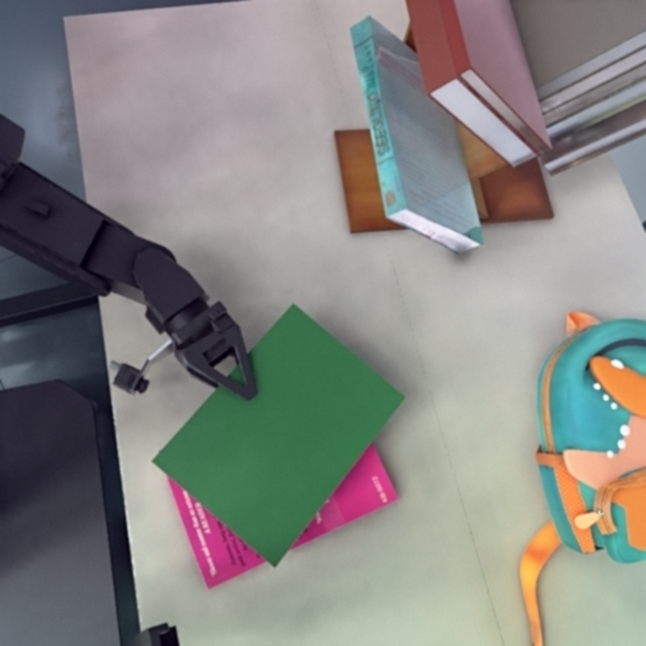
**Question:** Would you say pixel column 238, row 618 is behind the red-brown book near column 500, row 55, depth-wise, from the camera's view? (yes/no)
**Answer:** Yes.

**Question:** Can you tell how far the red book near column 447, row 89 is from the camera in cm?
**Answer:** 48.8cm.

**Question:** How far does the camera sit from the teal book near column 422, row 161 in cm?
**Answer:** 70.9cm.

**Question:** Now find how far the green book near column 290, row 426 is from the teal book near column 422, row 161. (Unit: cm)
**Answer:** 32.9cm.

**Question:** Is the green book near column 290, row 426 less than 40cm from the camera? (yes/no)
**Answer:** No.

